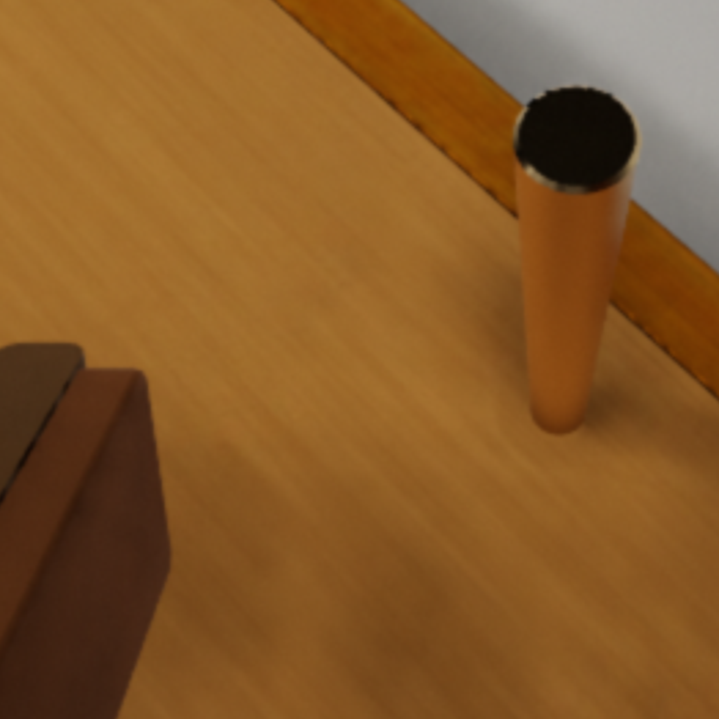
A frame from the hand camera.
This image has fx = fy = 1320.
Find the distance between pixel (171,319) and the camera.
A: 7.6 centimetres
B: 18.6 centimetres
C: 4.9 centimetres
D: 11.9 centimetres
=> D
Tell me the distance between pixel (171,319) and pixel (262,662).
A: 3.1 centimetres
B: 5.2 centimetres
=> A
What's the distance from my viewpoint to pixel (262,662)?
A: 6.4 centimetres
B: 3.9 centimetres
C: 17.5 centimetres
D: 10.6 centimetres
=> D
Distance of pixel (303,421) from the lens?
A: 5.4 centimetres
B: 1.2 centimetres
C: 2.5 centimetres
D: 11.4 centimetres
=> D
